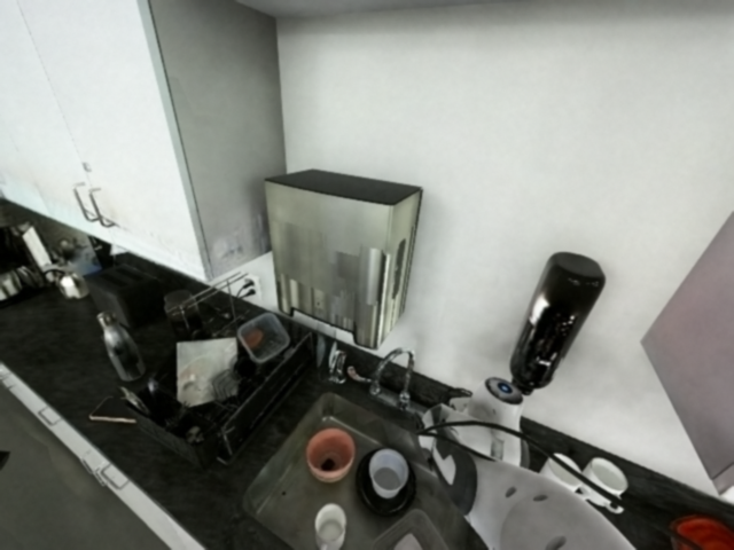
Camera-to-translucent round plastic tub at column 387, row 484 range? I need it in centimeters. About 88.2 cm.
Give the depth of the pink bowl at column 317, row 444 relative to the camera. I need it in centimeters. Depth: 92.7 cm.
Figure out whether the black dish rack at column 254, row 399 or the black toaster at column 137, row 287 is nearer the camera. Closer: the black dish rack
